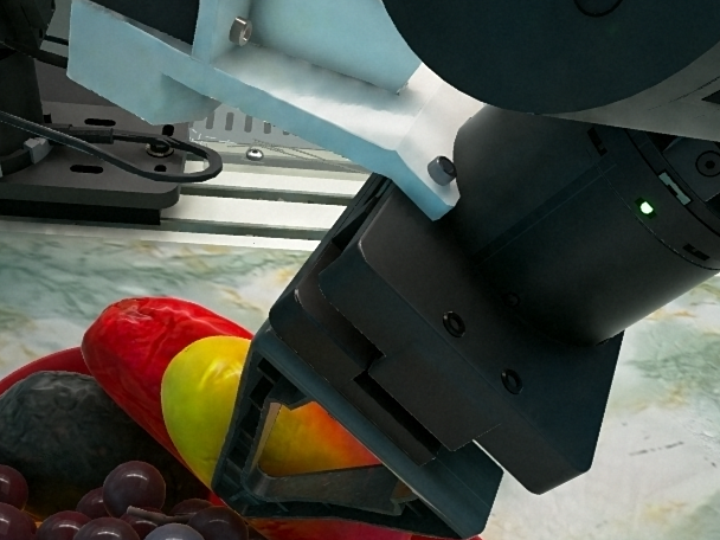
1. How much distance lies between the surface at x=526, y=119 and the surface at x=518, y=1, point to point?
about 8.6 centimetres
2. Estimate the depth separation of the surface at x=5, y=254 relative to the surface at x=518, y=1.
about 37.8 centimetres
3. Which is farther away in this picture, the surface at x=546, y=281 or the surface at x=257, y=182?
the surface at x=257, y=182
4. How distant is the surface at x=147, y=104 from the surface at x=5, y=254?
about 29.4 centimetres
